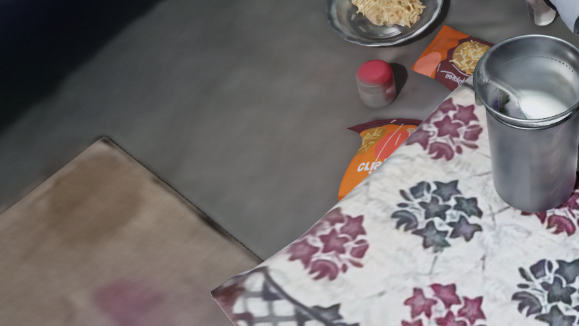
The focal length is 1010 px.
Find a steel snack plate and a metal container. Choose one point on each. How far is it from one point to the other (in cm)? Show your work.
Steel snack plate: at (368, 36), depth ≈ 153.8 cm
Metal container: at (527, 163), depth ≈ 104.8 cm
Offset across the image ≈ 25.7 cm
Depth offset = 153.8 - 104.8 = 49.0 cm
Distance = sqrt(offset across the image^2 + depth offset^2) = sqrt(25.7^2 + 49.0^2) = 55.3 cm
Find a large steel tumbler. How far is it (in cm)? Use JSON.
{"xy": [509, 92], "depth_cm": 108.5}
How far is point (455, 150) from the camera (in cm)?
119.7
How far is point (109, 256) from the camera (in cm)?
136.3
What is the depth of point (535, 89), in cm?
108.8
